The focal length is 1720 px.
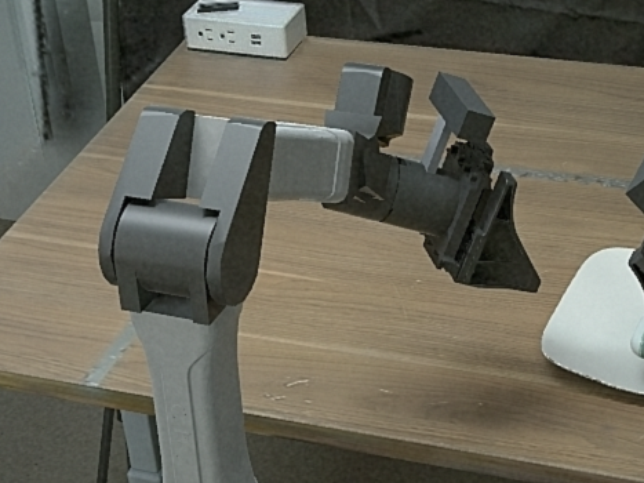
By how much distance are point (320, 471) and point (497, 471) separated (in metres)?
1.334

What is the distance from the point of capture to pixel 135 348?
1.685m

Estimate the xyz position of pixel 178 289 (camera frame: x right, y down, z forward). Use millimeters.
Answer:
(-94, 31, 1126)

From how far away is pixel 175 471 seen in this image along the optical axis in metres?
1.209

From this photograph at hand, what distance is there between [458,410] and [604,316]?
0.618ft

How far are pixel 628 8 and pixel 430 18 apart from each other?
0.257 m

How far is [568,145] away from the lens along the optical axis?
194.1cm

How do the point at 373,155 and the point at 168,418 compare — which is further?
the point at 373,155

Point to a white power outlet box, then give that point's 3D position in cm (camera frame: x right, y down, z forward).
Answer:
(247, 28), at (-9.3, -26.6, 216.3)

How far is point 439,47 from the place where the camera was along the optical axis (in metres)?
2.202

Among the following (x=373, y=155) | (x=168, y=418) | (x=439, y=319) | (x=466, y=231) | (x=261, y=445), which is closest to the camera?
(x=168, y=418)

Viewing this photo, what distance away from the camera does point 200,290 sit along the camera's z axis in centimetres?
111.5

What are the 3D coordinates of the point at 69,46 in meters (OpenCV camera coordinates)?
(-0.474, -0.366, 3.259)

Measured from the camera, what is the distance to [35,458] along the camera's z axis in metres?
2.918

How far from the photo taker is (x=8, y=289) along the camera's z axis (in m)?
1.790

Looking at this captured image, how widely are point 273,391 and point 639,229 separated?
0.441m

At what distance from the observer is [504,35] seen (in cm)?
215.6
